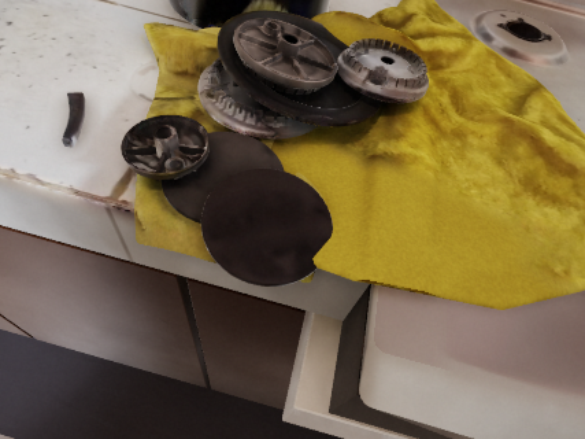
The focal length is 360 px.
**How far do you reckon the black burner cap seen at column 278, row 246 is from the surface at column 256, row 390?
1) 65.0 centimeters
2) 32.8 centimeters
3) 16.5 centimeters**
1)

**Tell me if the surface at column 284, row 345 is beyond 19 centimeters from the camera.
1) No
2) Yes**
2)

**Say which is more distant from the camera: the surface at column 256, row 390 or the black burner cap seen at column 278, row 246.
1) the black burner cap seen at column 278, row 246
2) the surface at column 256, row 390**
2)

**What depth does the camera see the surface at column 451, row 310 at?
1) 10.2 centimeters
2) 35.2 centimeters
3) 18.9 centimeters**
3)

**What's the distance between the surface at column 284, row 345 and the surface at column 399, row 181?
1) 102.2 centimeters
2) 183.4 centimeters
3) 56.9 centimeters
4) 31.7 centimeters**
4)

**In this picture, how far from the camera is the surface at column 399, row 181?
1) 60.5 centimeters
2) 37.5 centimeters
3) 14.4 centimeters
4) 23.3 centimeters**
4)

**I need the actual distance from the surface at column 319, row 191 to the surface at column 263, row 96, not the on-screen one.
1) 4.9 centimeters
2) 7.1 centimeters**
2)

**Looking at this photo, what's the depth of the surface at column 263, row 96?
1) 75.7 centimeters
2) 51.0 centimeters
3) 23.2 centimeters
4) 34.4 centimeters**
3)

